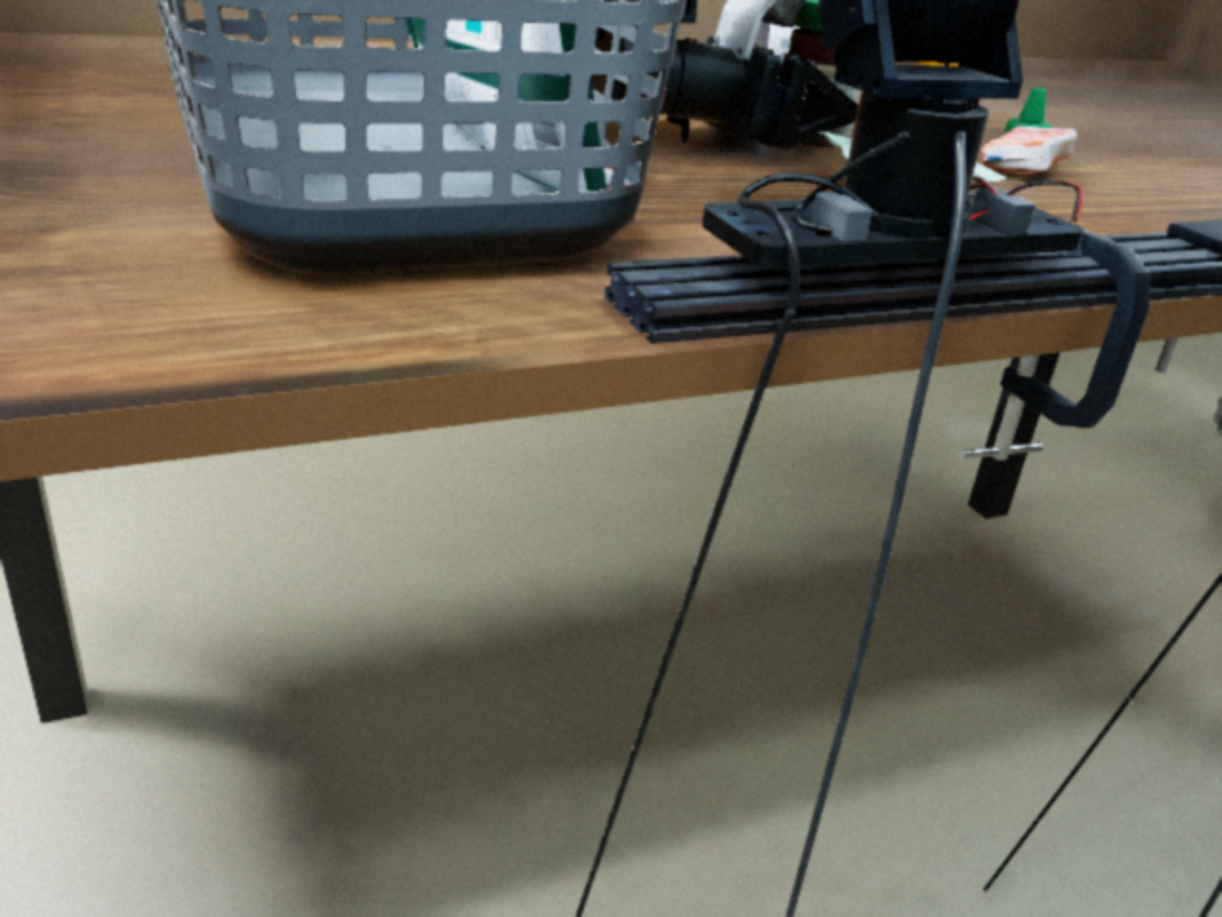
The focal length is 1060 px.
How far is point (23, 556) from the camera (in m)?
1.125
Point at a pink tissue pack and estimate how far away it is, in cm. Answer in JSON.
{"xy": [1005, 155], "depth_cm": 83.9}
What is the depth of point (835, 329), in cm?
53.3
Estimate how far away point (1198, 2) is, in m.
1.521
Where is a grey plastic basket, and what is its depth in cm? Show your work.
Position in the image: (419, 180)
Endpoints: (189, 137), (654, 137)
Size in the image = 654 - 189 = 465 px
True size ~ 24.4 cm
Distance from the camera = focal length * true size / size in the image = 1060 * 24.4 / 465 = 55.6 cm
